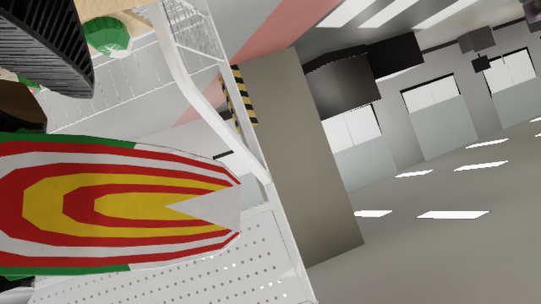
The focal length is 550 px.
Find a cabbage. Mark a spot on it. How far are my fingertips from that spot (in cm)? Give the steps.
Where the fingertips would meet: at (91, 202), depth ≈ 20.1 cm
Cabbage: at (46, 214), depth ≈ 19.7 cm
Ahead = object depth - fingertip depth = 19.7 - 20.1 = -0.4 cm
Right of the fingertips ≈ -1.5 cm
Down from the fingertips ≈ 0.4 cm
Distance = √(ahead² + right² + down²) = √((-0.4)² + (-1.5)² + 0.4²) = 1.6 cm
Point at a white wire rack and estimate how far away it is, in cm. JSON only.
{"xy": [292, 276], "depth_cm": 89.7}
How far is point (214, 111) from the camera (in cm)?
71.7
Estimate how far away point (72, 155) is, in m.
0.20
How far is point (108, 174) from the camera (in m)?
0.20
